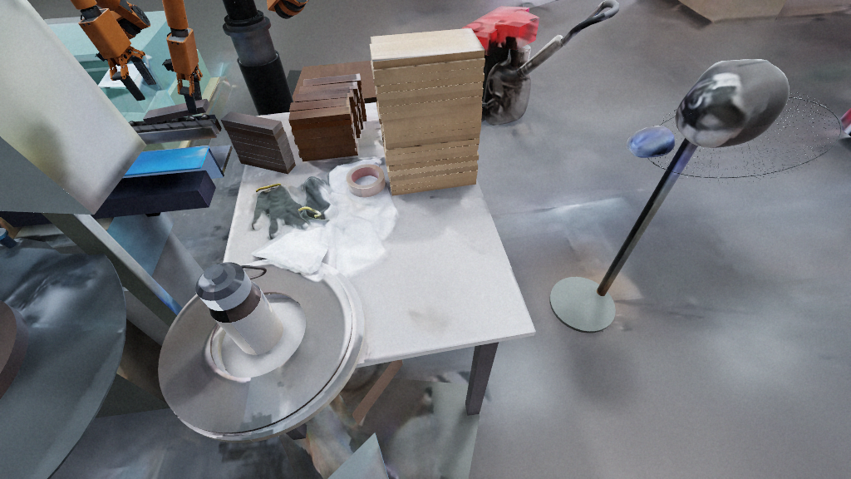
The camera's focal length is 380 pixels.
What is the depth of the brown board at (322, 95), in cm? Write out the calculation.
True size: about 18.2 cm
Edges: (295, 95), (353, 95)
Size in pixels = 353 - 295 = 58 px
Distance = focal length * true size / size in pixels = 380 * 18.2 / 58 = 119.2 cm
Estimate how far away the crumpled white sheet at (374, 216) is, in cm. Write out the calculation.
True size: about 17.0 cm
Edges: (335, 221), (398, 214)
Size in pixels = sqrt((398 - 335)^2 + (221 - 214)^2) = 63 px
Distance = focal length * true size / size in pixels = 380 * 17.0 / 63 = 102.5 cm
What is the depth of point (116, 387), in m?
1.337
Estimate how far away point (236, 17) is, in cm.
132.1
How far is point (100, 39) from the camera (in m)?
0.892
